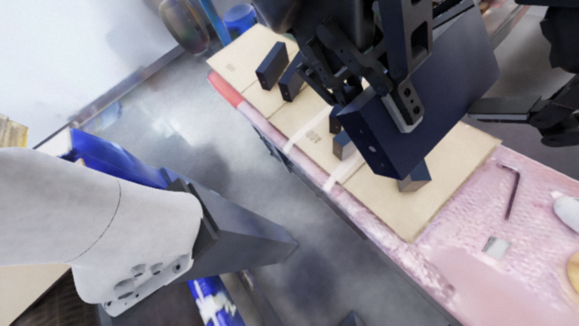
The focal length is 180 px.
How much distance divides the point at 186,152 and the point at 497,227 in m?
1.834

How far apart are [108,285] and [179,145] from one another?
5.351 ft

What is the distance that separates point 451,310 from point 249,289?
73.5 cm

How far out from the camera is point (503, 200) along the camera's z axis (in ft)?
1.217

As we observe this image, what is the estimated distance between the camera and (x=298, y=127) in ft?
1.827

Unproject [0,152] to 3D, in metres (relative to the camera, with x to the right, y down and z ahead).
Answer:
(-0.241, -0.009, 0.150)

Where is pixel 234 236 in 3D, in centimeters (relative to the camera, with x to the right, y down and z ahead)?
(-12.5, 16.6, 40.4)

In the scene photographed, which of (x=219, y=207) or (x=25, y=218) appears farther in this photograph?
(x=219, y=207)

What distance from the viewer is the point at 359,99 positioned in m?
0.160

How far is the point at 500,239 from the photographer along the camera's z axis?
344 millimetres

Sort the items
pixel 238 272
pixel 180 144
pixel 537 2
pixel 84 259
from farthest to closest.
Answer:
pixel 180 144 → pixel 238 272 → pixel 84 259 → pixel 537 2

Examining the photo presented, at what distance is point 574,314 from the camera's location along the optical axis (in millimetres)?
288

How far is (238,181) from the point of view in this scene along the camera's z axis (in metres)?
1.344

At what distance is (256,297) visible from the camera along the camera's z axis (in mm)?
781

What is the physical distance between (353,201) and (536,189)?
357mm

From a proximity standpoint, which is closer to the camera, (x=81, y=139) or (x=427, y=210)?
(x=427, y=210)

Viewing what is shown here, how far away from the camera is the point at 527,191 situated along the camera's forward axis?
0.369 metres
